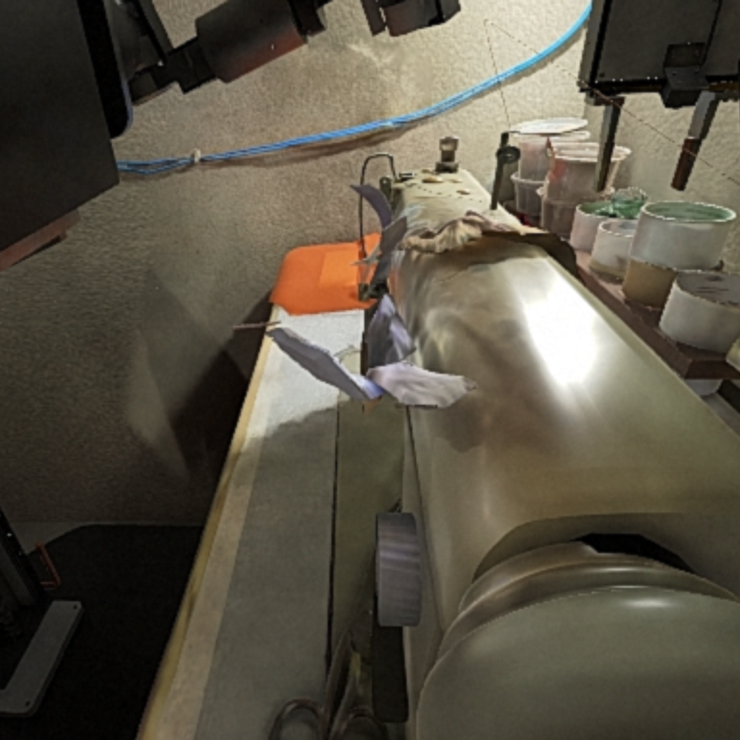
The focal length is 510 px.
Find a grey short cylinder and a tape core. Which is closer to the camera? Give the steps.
Grey short cylinder: pixel (390, 532), depth ≈ 20.9 cm
Tape core: pixel (700, 239), depth ≈ 48.9 cm
Comparison: 20.9 < 48.9
Closer to the camera: grey short cylinder
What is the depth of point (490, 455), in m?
0.148
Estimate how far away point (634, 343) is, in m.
0.186
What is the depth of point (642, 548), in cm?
12.5
